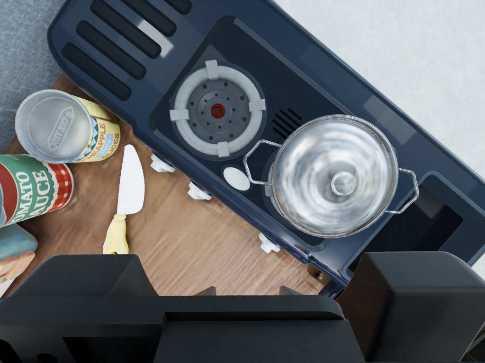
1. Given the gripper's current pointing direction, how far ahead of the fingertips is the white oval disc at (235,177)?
That'd be 0.102 metres.
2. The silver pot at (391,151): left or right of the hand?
Right!
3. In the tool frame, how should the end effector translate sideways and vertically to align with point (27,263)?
Go 0.235 metres to the left and 0.067 metres down.
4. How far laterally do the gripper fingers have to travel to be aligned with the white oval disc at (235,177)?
I'd say 0.010 metres to the left.
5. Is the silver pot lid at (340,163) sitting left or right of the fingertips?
For the silver pot lid at (340,163), it's right.
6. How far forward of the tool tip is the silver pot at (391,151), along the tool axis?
0.073 metres from the fingertips.
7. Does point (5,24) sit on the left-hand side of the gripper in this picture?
yep
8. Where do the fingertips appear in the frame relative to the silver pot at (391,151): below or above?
In the frame, the fingertips are below the silver pot at (391,151).
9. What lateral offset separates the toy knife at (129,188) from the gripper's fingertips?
0.129 metres to the left.
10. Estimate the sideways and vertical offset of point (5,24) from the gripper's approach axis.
To line the gripper up with point (5,24) in its own frame, it should move 0.198 metres to the left and 0.156 metres up.
